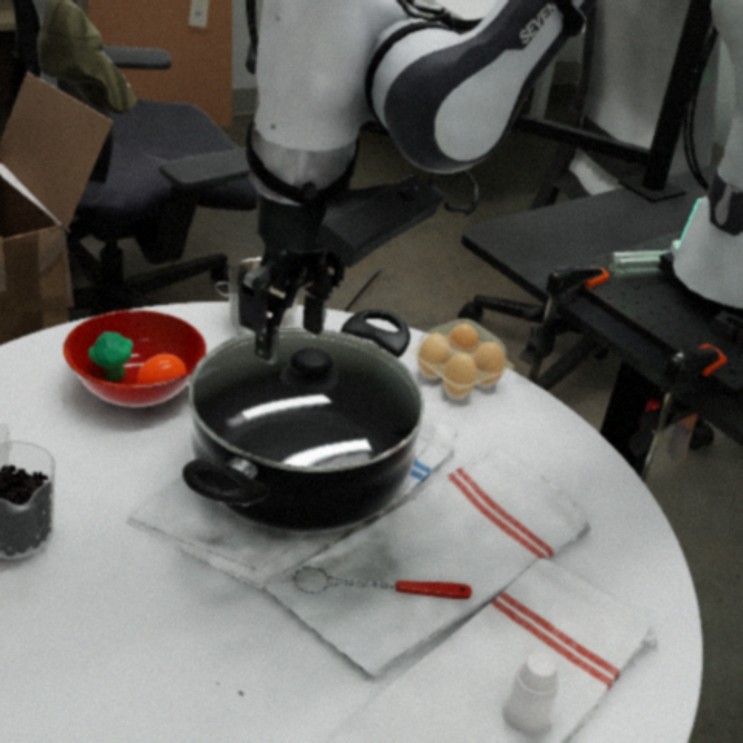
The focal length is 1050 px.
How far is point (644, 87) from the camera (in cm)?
219.7
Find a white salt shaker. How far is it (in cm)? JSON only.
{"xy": [522, 712], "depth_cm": 91.0}
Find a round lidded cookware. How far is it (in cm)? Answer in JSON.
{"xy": [338, 392], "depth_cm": 107.8}
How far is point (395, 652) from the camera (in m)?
0.971
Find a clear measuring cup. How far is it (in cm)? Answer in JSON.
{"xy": [14, 530], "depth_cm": 97.8}
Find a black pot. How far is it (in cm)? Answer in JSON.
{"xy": [263, 506], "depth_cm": 103.9}
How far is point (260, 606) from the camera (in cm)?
100.3
